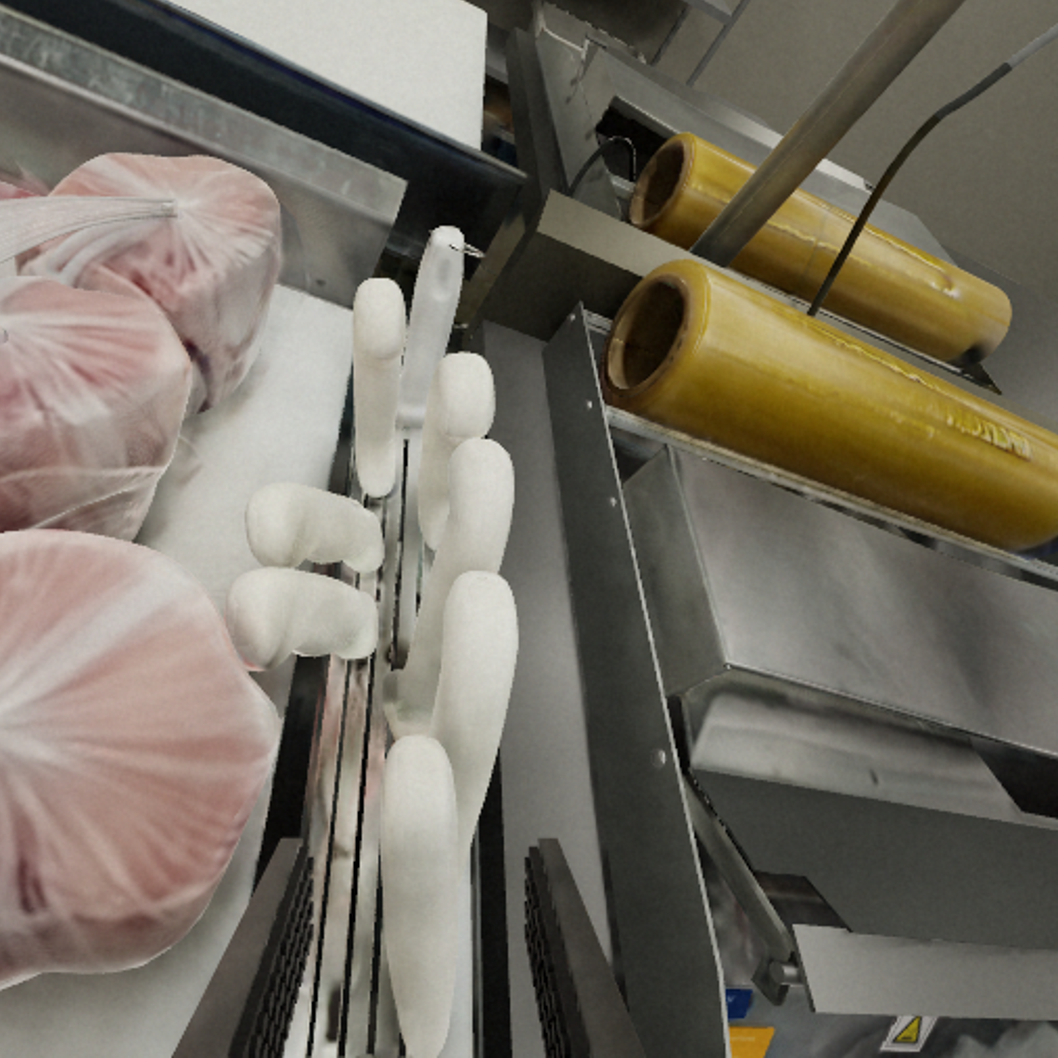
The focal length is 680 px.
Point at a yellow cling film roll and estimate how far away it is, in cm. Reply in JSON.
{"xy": [801, 369], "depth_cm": 40.0}
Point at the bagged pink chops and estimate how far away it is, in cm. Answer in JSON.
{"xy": [101, 831], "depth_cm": 16.5}
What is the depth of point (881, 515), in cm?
47.5
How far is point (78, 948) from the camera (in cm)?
16.5
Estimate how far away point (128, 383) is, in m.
0.26
